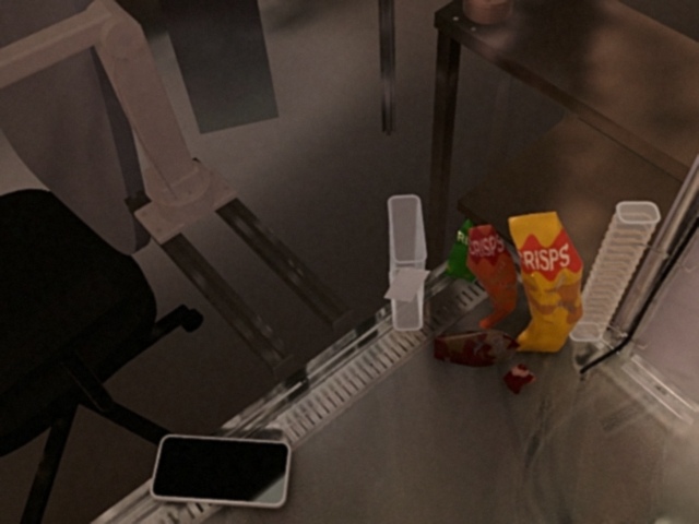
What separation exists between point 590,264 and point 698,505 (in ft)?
1.052

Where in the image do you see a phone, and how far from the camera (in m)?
[232,466], 0.813 m

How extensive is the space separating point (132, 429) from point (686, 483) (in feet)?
3.739

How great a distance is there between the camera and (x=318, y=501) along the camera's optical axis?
0.801m

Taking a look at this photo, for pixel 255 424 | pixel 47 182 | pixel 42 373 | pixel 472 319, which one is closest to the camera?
pixel 255 424

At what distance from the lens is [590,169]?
105.1 cm

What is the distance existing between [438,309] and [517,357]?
4.54 inches

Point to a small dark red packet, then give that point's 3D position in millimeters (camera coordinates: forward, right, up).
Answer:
(519, 377), at (832, 195, -133)

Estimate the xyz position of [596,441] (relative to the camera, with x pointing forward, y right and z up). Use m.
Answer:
(0.822, 0.281, -0.204)

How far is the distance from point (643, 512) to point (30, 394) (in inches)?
37.29

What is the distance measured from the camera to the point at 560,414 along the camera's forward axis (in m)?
0.844

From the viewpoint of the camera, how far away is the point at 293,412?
858 millimetres

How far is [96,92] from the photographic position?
94.4 centimetres

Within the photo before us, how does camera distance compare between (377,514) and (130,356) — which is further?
(130,356)

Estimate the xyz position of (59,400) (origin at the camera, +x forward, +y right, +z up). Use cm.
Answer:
(120.0, -48.1, -22.9)

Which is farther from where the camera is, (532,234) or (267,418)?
(267,418)

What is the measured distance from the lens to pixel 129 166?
3.406ft

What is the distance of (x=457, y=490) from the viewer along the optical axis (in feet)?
2.624

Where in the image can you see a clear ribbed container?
(614, 281)

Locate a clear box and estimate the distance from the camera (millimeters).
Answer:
(402, 274), 809 millimeters

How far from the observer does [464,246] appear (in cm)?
88.7
